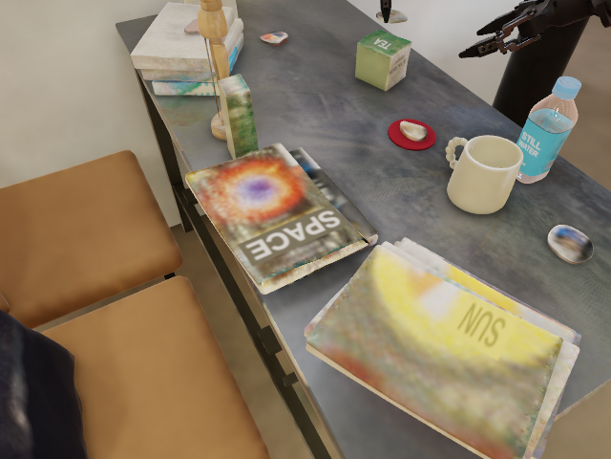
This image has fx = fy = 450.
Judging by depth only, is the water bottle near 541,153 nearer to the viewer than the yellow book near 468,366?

No.

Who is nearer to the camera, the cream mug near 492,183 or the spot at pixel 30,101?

Between the cream mug near 492,183 and the spot at pixel 30,101, the one that comes first in depth is the cream mug near 492,183.

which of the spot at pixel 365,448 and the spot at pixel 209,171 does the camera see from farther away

Of the spot at pixel 365,448 and the spot at pixel 209,171, the more distant from the viewpoint is the spot at pixel 209,171.

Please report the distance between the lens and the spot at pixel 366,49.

The spot at pixel 366,49 has a depth from the camera of 34.7 inches.

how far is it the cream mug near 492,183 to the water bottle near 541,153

The estimated distance from the water bottle near 541,153 to the cream mug near 492,183 is 4.4 inches.

